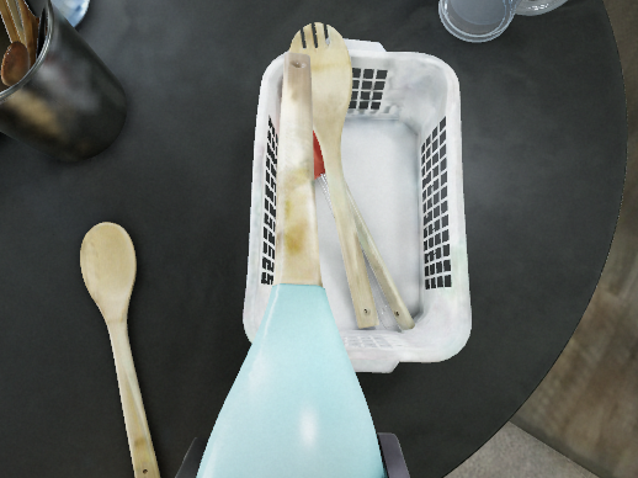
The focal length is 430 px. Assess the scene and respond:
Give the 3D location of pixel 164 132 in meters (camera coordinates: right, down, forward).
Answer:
(-0.189, -0.130, 0.522)

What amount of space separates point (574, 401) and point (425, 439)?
0.962m

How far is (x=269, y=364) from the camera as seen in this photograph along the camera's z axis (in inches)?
4.92

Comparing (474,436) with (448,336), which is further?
(474,436)

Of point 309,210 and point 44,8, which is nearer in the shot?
point 309,210

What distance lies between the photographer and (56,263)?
49.7 centimetres

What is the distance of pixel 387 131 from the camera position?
1.697ft

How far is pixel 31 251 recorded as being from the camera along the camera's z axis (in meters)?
0.499

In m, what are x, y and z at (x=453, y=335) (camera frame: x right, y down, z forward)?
(0.117, 0.084, 0.371)

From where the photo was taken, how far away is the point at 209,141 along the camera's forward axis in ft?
1.705

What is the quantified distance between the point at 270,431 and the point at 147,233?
0.436 m

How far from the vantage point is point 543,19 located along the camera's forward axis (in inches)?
21.33

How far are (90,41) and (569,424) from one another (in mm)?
1392

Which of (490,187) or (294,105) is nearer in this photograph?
(294,105)

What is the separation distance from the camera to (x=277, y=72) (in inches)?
16.50

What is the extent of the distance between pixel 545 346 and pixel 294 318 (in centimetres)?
43.6

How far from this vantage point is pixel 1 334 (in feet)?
1.587
